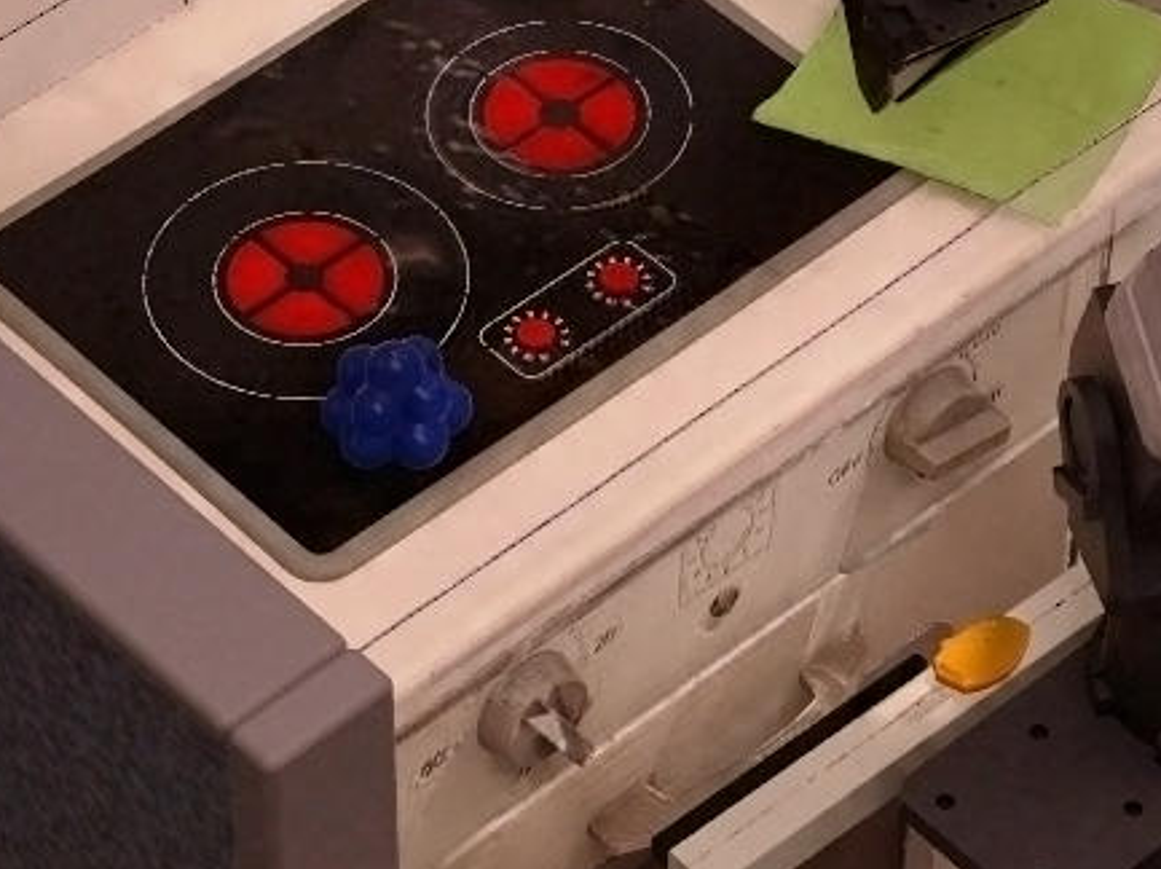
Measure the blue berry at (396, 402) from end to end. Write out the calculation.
Actual size ≈ 4.8 cm
Edge pixels: (321, 402), (471, 402)
Size in pixels = 471 − 321 = 150 px
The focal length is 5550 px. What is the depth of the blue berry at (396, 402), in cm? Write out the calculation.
Distance from the camera = focal length × actual size / size in pixels = 5550 × 4.8 / 150 = 177.6 cm
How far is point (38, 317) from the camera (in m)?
1.819
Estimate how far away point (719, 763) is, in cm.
192.0
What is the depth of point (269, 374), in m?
1.803
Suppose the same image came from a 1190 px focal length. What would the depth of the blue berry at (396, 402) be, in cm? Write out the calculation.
Distance from the camera = focal length × actual size / size in pixels = 1190 × 4.8 / 150 = 38.1 cm
